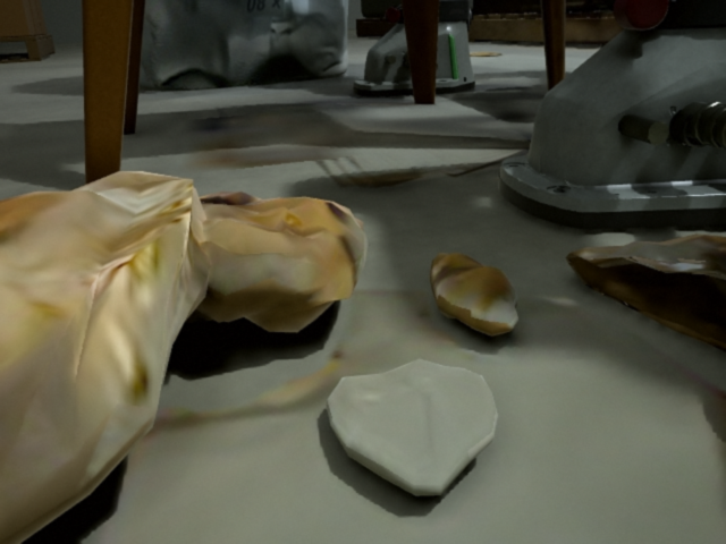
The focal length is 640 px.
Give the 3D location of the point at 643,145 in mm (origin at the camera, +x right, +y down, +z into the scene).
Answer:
(180, -81, 411)

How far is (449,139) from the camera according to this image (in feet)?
2.398

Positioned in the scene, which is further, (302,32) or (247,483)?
(302,32)

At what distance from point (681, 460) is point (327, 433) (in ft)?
0.382

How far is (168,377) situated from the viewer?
0.877 ft

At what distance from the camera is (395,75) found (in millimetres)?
1124

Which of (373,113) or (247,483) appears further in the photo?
(373,113)

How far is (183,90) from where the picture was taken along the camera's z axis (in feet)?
4.601

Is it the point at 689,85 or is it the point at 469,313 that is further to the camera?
the point at 689,85

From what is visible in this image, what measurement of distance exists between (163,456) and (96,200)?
99 millimetres

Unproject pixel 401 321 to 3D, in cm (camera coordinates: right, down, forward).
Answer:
(1.8, 2.4, 30.7)

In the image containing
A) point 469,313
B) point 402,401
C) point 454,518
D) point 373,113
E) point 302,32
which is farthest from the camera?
point 302,32

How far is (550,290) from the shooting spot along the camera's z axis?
1.088 feet

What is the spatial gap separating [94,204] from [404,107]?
32.17 inches

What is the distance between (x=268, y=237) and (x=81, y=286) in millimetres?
95

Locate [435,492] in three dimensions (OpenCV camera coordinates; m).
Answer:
(0.021, 0.063, 0.183)

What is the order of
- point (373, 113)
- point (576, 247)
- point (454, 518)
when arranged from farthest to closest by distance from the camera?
point (373, 113) > point (576, 247) > point (454, 518)

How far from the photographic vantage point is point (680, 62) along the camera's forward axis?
0.401m

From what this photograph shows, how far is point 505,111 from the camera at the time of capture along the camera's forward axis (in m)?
0.912

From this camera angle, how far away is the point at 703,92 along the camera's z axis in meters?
0.399

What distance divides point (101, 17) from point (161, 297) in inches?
16.86

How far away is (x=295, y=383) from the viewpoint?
0.259 meters

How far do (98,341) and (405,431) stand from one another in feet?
0.310
